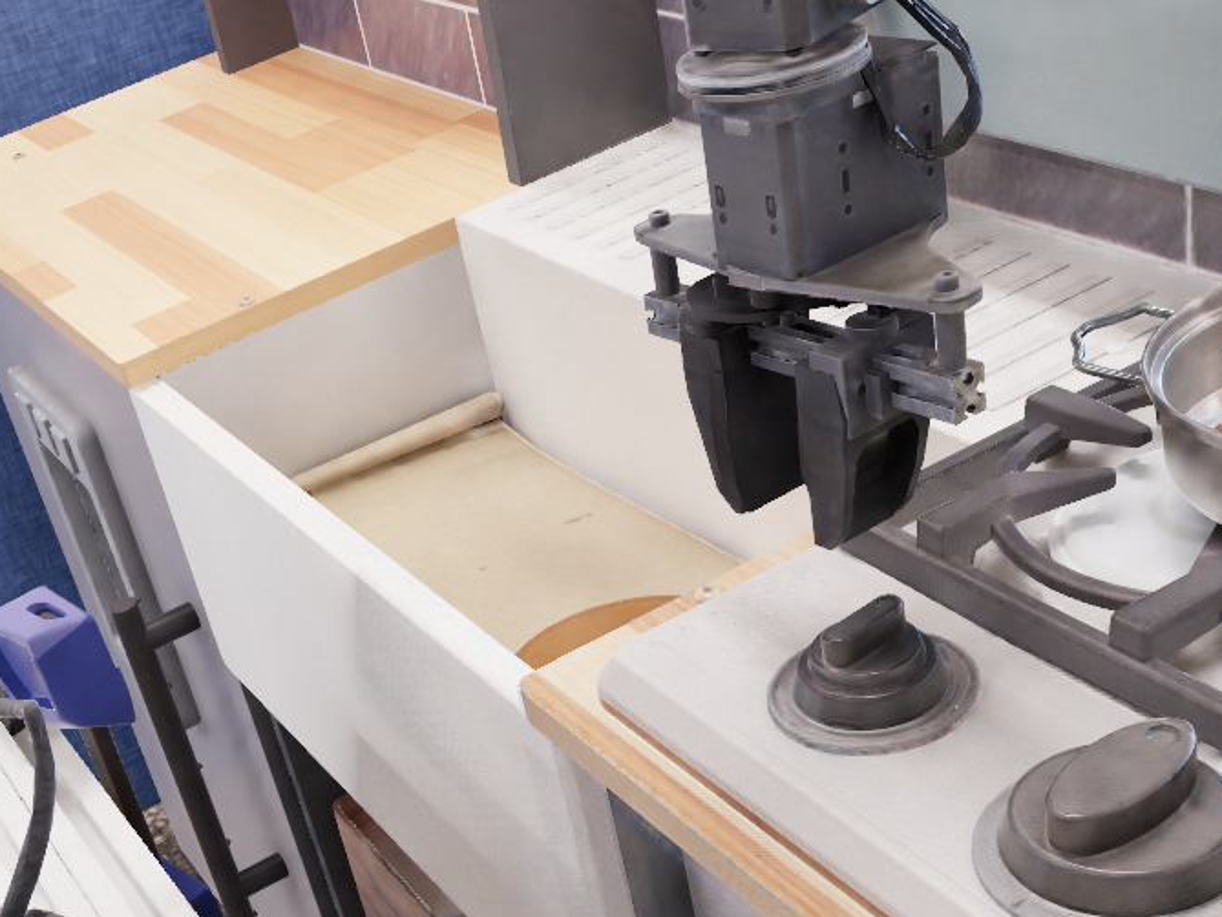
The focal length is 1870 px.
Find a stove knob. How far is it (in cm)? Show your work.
Position in the image: (842, 664)
Endpoints: (804, 714), (930, 637)
Size in the image = √((930 - 804)² + (714 - 637)²) = 148 px
Real size ≈ 3.5 cm
Depth = focal length · real size / size in the image = 1870 · 3.5 / 148 = 44.2 cm
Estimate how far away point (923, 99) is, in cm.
39.7
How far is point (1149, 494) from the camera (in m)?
0.476
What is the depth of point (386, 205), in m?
0.842
